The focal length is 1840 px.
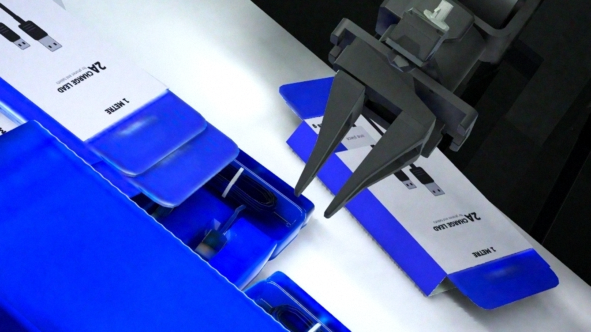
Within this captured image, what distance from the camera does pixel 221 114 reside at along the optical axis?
4.106 ft

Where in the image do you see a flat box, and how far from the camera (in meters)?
(183, 181), 1.095 meters

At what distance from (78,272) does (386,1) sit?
1.084 ft

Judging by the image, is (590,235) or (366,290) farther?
(590,235)

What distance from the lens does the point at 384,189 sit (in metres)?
1.233

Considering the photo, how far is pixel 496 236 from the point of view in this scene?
1256 millimetres

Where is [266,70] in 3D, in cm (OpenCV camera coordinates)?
(-2.1, -6.9, 132.4)

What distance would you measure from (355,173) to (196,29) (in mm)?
253

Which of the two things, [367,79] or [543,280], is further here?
[543,280]

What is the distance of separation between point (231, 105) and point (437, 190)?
154mm

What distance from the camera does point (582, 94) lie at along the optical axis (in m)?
1.730

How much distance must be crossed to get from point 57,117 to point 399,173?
27.8 centimetres

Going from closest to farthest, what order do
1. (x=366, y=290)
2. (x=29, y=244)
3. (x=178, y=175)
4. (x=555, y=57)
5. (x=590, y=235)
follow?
1. (x=29, y=244)
2. (x=178, y=175)
3. (x=366, y=290)
4. (x=555, y=57)
5. (x=590, y=235)

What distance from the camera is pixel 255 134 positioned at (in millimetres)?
1253

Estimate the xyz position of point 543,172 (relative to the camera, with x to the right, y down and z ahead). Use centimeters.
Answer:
(40.6, 1.1, 300.5)

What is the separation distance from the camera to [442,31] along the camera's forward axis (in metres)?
1.052

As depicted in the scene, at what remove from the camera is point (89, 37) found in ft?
3.806

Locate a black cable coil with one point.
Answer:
(246, 186)

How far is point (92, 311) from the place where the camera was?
870mm
